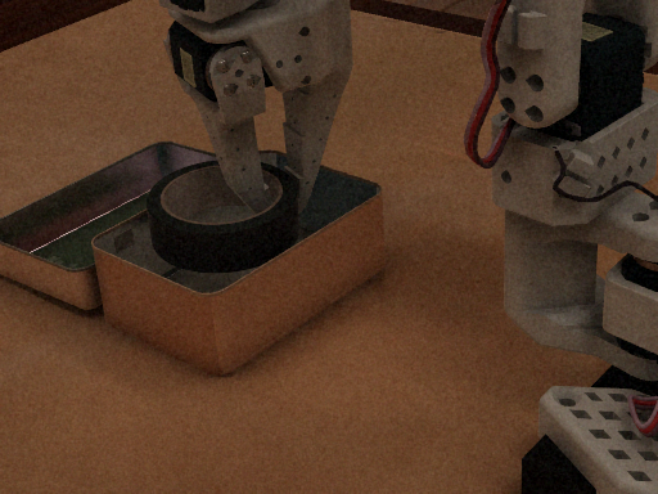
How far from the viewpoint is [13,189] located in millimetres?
644

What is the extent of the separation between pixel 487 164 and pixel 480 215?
8.66 inches

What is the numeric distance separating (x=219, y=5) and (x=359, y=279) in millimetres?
143

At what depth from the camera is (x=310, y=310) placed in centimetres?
51.7

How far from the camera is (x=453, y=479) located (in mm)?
428

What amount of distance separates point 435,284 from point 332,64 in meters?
0.11

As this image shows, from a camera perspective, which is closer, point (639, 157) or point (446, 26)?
point (639, 157)

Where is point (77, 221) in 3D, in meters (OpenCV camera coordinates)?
(-0.121, -0.012, 0.600)

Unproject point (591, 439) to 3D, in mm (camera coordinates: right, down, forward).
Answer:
(82, 60, 387)

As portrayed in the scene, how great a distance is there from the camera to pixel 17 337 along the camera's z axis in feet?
1.71

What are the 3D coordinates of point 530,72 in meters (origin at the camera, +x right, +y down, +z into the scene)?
(0.058, -0.050, 0.359)

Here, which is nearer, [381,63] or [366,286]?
[366,286]

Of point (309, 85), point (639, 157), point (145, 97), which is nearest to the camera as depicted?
point (639, 157)

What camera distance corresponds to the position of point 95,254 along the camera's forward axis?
0.51 m

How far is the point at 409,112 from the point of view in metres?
0.70

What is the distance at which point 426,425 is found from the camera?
0.45 m

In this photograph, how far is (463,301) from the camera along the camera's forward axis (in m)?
0.53

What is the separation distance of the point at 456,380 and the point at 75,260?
19.5 cm

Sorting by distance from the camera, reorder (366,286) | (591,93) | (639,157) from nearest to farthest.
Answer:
1. (591,93)
2. (639,157)
3. (366,286)

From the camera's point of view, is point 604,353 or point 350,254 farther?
point 350,254

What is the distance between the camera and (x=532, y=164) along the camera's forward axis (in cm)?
38.0

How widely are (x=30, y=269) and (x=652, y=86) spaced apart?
36.9 cm
